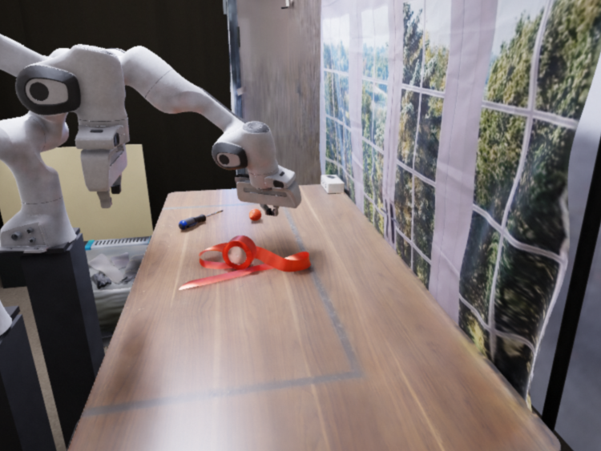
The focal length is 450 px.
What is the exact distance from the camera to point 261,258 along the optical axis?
4.269 ft

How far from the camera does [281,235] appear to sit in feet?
4.865

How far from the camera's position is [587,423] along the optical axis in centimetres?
163.9

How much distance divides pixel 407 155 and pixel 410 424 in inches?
26.22

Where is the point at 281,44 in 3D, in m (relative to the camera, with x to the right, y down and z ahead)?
(-0.125, -1.215, 2.971)

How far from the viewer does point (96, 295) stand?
2323 mm

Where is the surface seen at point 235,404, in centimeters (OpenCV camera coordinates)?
(-11.0, 30.7, 78.8)

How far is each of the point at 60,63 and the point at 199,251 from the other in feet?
2.262

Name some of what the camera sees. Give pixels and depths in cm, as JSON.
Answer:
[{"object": "red ribbon", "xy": [244, 249], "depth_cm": 122.8}]

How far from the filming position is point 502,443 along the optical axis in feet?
2.296

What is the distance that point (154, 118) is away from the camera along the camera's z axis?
294.7cm

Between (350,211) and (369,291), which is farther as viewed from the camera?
(350,211)

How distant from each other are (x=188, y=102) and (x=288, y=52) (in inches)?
77.54

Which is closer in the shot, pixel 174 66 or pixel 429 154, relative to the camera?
pixel 429 154

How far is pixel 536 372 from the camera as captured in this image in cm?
189.6

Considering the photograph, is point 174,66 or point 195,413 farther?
point 174,66

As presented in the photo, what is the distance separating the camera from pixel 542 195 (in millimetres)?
652

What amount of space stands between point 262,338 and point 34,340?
201.7cm
